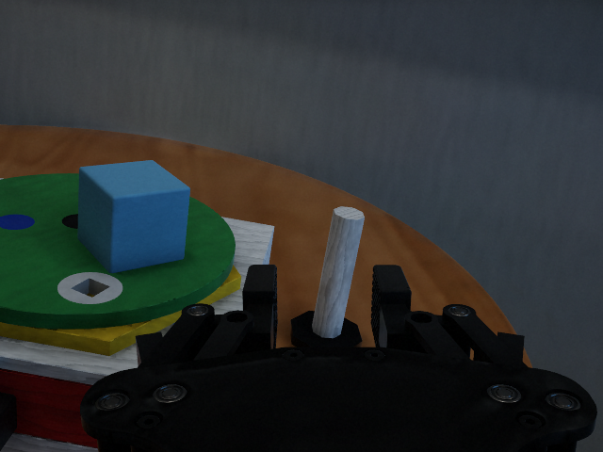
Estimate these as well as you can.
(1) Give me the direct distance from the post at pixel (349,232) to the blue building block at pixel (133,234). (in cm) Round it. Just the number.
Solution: 15
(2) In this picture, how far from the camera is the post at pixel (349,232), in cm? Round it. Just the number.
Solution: 36
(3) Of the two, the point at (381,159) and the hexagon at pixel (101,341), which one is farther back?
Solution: point at (381,159)
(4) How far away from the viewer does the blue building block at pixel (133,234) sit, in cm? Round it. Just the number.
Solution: 24
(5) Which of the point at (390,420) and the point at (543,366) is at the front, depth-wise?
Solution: point at (390,420)
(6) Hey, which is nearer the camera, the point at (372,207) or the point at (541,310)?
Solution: point at (372,207)
